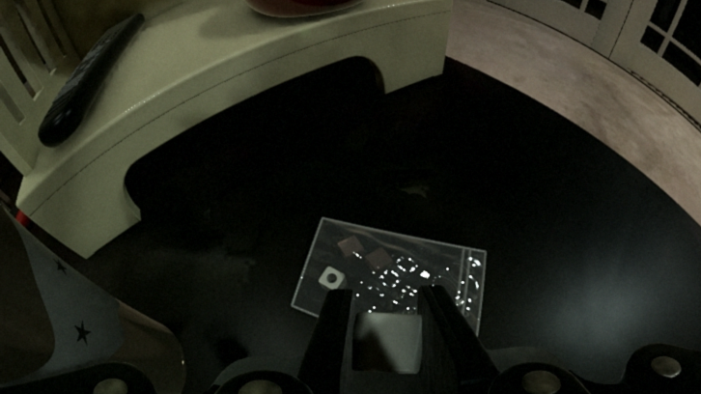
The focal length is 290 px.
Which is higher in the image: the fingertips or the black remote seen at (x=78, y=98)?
the black remote seen at (x=78, y=98)

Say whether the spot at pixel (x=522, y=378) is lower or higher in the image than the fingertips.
lower

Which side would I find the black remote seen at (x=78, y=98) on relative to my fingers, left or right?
left

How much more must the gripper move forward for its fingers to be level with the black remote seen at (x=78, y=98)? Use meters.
0.064

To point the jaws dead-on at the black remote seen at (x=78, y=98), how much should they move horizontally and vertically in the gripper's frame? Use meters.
left: 0.216 / up: 0.098

